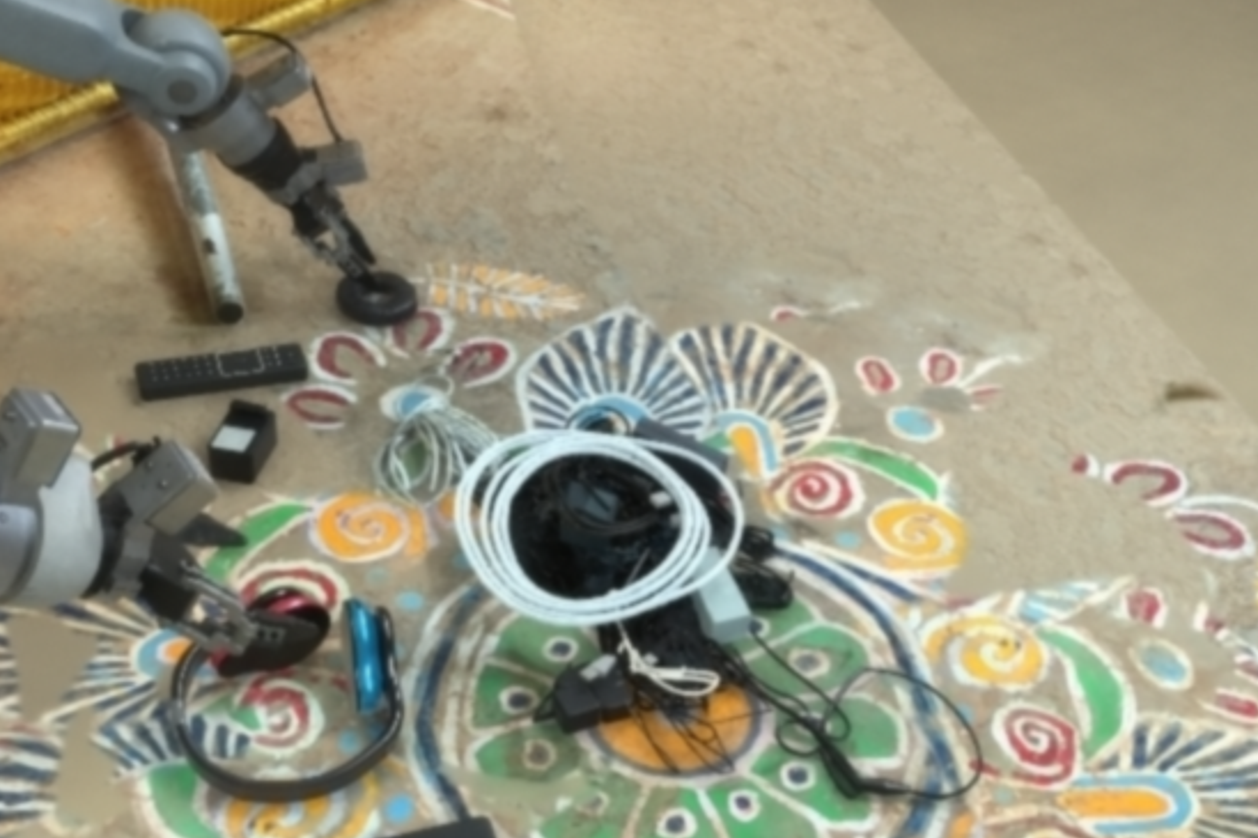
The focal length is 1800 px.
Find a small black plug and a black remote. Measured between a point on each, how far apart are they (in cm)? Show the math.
Small black plug: at (595, 701), depth ≈ 146.7 cm
Black remote: at (177, 377), depth ≈ 172.6 cm
Difference in the image plane ≈ 51.2 cm
Depth difference = 172.6 - 146.7 = 25.9 cm
Total distance = √(difference in the image plane² + depth difference²) = √(51.2² + 25.9²) = 57.4 cm
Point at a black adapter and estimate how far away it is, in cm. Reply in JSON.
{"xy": [233, 458], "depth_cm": 163.1}
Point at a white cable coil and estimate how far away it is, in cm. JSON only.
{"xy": [563, 444], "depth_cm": 163.4}
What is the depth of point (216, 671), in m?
1.432
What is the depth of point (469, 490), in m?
1.610
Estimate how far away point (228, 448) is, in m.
1.628
